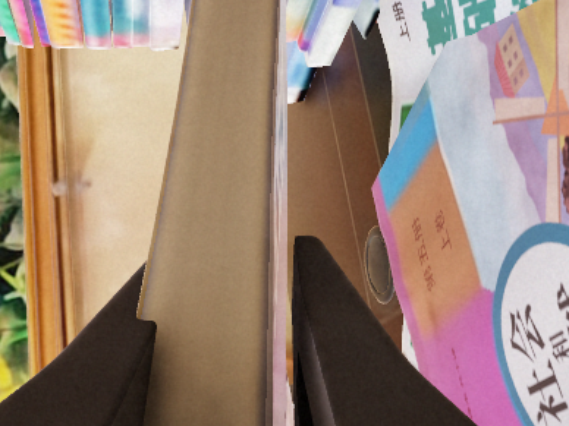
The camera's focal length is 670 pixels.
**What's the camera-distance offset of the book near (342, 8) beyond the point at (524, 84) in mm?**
106

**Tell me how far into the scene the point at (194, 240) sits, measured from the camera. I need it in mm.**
66

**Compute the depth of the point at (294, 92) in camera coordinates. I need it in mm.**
634

